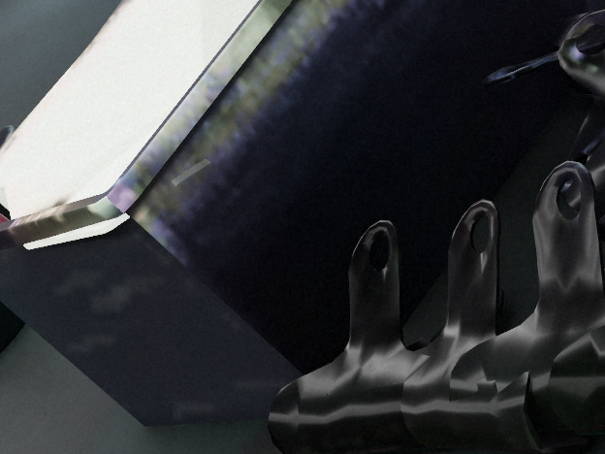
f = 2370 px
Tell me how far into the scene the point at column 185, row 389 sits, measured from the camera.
497 millimeters
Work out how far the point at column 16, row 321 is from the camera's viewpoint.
676 millimeters
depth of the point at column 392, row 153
464 millimeters
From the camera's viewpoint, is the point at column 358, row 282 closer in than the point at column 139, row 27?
yes
